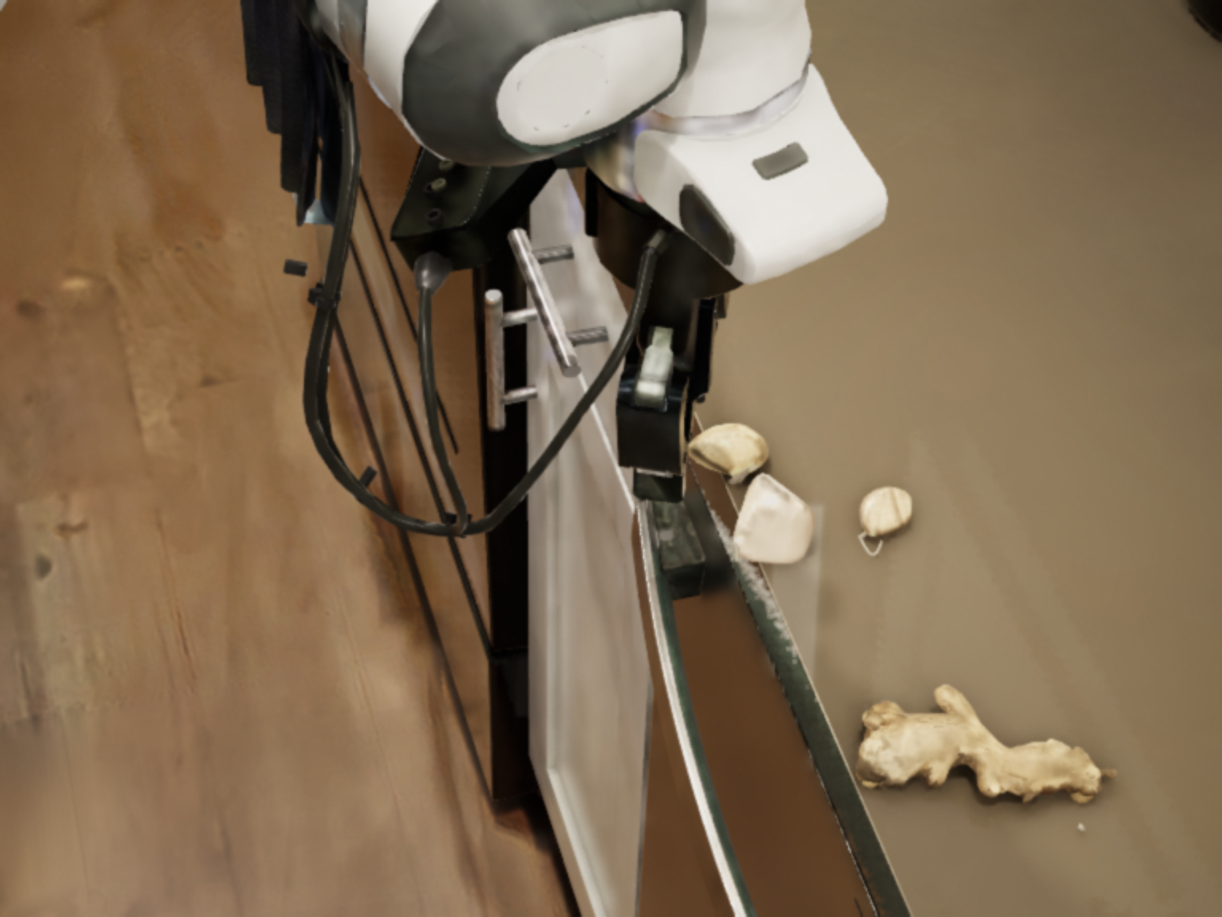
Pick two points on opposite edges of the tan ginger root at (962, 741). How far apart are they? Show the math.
True size ≈ 9.7 cm
Edge pixels: (865, 731), (1088, 754)
Size in the image = √((1088 - 865)² + (754 - 731)²) = 224 px
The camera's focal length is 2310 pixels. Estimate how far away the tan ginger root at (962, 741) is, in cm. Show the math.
Depth = focal length · true size / size in the image = 2310 · 9.7 / 224 = 100.0 cm
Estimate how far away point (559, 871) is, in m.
2.049
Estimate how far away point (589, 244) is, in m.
1.375
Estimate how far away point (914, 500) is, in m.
1.127
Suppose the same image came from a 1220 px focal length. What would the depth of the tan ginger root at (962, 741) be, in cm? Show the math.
Depth = focal length · true size / size in the image = 1220 · 9.7 / 224 = 52.8 cm
